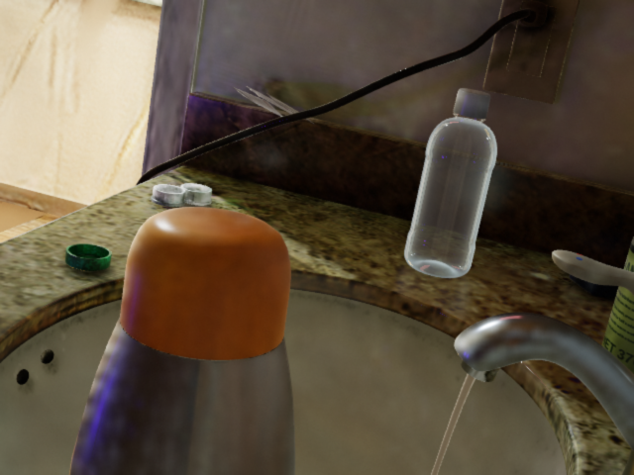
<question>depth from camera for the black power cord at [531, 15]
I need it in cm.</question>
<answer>approx. 87.3 cm</answer>
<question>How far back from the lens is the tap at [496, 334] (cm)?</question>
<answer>approx. 52.2 cm</answer>
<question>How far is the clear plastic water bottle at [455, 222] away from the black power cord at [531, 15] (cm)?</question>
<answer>approx. 22.0 cm</answer>
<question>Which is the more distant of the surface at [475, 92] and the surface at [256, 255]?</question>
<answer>the surface at [475, 92]</answer>
